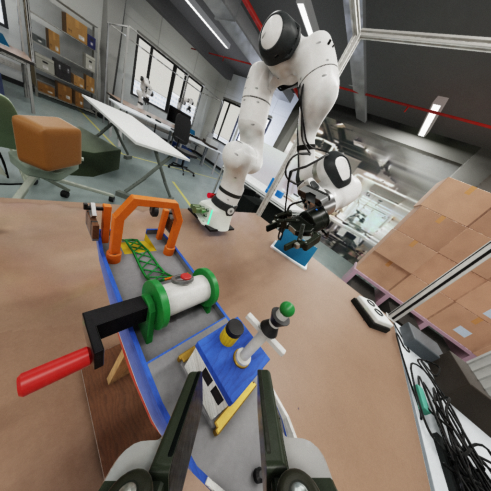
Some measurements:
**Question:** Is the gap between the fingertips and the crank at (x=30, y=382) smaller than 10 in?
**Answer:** Yes

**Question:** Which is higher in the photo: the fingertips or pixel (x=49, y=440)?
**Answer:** The fingertips

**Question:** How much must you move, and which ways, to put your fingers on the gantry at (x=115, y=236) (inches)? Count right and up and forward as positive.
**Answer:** (-6.6, 3.0, 5.6)

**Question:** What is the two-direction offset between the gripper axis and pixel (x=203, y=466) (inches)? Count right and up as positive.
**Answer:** (-1.0, -4.0)

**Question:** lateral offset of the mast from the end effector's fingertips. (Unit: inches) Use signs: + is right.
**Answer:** 1.1

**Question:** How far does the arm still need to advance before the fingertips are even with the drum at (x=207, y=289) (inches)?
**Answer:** 5.4

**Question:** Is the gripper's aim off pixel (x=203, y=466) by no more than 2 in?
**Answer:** No

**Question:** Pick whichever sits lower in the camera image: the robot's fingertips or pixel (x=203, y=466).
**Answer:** Pixel (x=203, y=466)

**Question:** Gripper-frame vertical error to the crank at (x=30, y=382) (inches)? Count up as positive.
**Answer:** -0.5

